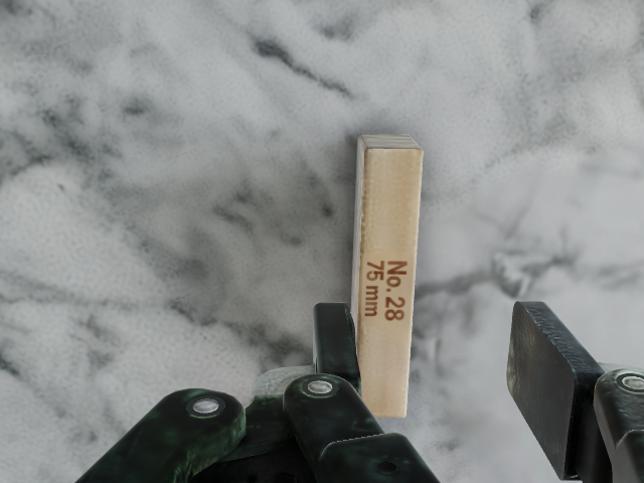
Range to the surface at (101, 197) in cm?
Maybe 21.7 cm.
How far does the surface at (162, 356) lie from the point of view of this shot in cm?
Roughly 23.2 cm.
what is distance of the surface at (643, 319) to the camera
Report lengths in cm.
That's 23.3 cm.
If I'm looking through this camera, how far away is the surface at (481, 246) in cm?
22.4 cm or so.
